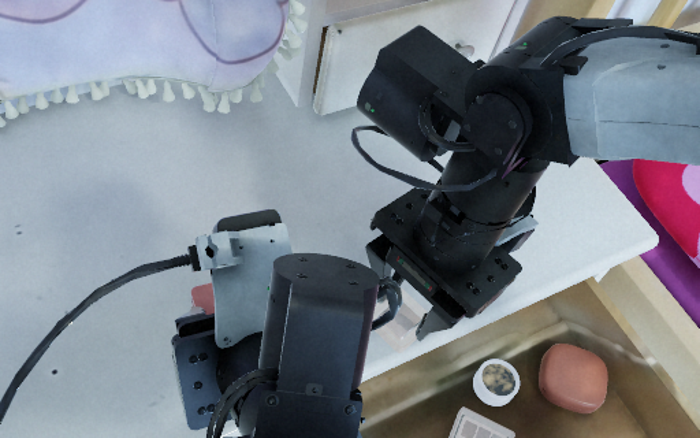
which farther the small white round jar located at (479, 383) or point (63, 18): The small white round jar located at (479, 383).
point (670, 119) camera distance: 13.5 in.
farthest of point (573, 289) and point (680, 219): Point (680, 219).
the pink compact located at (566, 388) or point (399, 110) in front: Point (399, 110).
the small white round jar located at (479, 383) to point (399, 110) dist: 15.3 in.
